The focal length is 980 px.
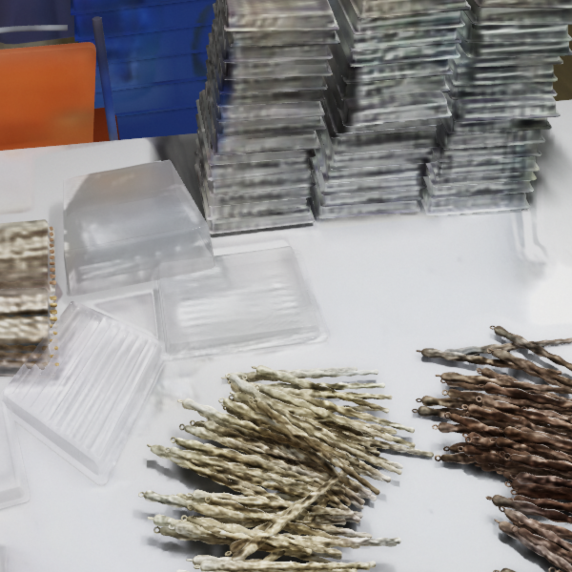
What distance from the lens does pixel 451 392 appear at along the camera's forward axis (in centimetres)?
106.6

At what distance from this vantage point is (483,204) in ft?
4.519

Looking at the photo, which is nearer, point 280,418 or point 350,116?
point 280,418

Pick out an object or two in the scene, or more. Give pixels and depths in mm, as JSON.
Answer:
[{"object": "empty clear tray", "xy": [99, 368], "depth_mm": 1132}]

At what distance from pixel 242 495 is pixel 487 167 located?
58.5 cm

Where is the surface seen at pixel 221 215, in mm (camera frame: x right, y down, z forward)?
(-88, -96, 1338)

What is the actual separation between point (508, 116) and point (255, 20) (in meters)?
0.352

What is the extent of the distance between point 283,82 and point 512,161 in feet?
1.080

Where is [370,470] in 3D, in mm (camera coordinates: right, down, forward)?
(82, 180, 996)

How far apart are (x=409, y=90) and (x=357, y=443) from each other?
473 mm

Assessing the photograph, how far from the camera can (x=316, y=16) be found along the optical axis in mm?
1160

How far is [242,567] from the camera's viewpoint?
2.969 feet

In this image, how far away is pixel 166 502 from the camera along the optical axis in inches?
38.15

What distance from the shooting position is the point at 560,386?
1.102 meters

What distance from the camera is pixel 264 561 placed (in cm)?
91.2

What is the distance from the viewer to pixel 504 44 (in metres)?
1.212

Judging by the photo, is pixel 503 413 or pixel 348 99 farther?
pixel 348 99
